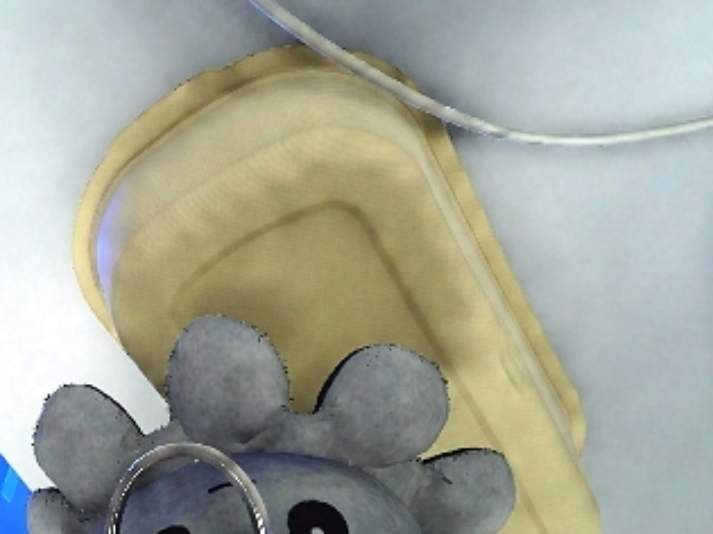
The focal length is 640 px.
Prompt: The spot at pixel x=69, y=311 — depth?
Response: 186 millimetres, roughly.

Prompt: What's the distance from my viewpoint to the spot at pixel x=671, y=315?
Response: 227 millimetres or so.

Prompt: Which is the far one, the spot at pixel x=297, y=469 or the spot at pixel x=637, y=494?
Response: The spot at pixel x=637, y=494 is further.

Prompt: What depth does the camera see the spot at pixel x=28, y=166 at?
Response: Close to 169 millimetres.

Prompt: Next, the distance between the spot at pixel x=671, y=315 and the spot at pixel x=297, y=469.
Response: It's about 167 millimetres.

Prompt: What's the 3D distance the spot at pixel x=69, y=311 to the spot at pixel x=394, y=408?
Response: I'd say 121 millimetres.

